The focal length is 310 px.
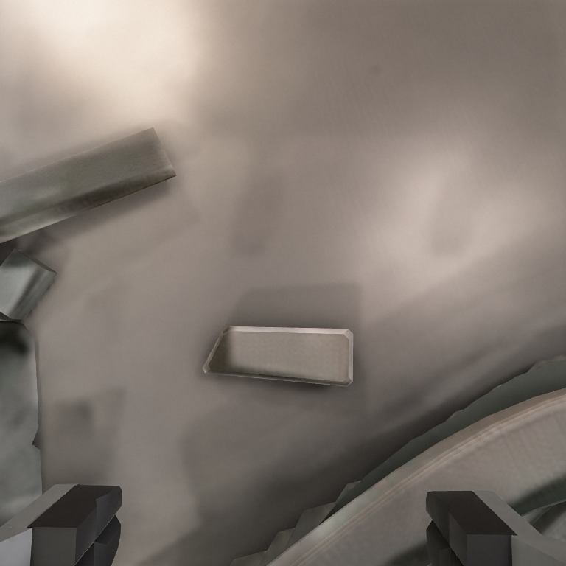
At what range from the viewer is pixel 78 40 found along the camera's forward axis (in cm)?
15.7

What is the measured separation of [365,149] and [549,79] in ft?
0.34

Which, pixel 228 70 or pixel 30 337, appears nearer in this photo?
pixel 30 337

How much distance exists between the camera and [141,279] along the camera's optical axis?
5.55 inches

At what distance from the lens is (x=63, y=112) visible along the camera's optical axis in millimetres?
152

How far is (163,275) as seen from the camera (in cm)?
14.1

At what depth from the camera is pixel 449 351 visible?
0.456 ft

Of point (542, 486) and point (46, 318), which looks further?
point (46, 318)

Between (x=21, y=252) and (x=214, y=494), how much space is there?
131 mm

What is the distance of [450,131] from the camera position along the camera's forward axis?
0.15m

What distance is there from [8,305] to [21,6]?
153 mm

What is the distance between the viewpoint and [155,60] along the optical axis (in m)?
0.16

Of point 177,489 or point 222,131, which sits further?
point 222,131

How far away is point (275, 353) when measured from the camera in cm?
12.4

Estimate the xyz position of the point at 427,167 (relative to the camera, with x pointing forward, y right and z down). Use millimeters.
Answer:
(151, 70, -55)

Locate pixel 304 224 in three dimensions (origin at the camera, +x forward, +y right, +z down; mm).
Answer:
(146, 10, -27)

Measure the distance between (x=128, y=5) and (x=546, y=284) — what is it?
24.6 centimetres
